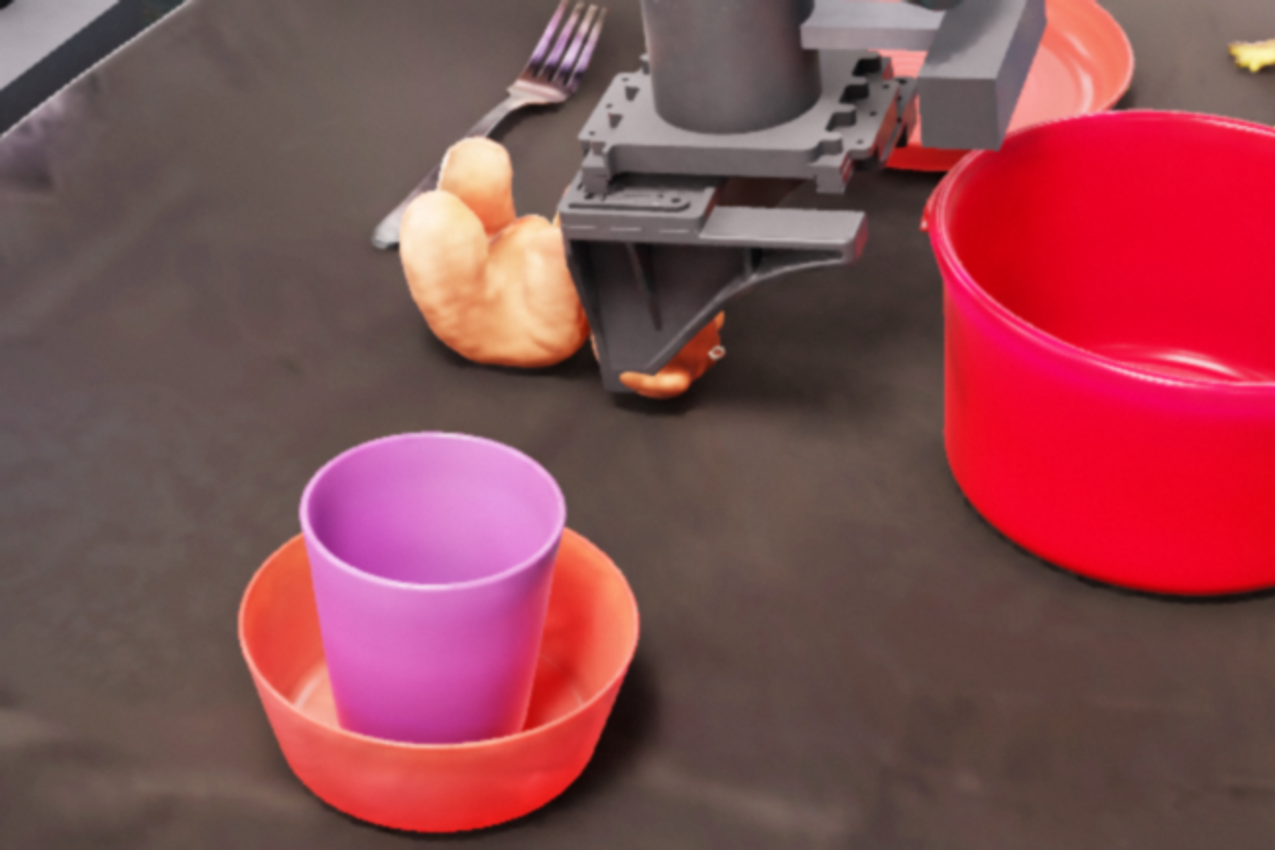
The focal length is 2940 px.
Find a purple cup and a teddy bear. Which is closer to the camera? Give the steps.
Purple cup: at (424, 561), depth ≈ 88.9 cm
Teddy bear: at (459, 241), depth ≈ 101.2 cm
Comparison: 88.9 < 101.2
Closer: purple cup
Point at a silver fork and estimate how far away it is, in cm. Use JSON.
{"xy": [526, 91], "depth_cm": 121.7}
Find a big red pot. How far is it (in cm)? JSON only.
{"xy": [1165, 305], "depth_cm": 107.6}
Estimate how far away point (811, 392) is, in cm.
105.5
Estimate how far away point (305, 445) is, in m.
1.007
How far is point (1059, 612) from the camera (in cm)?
95.9
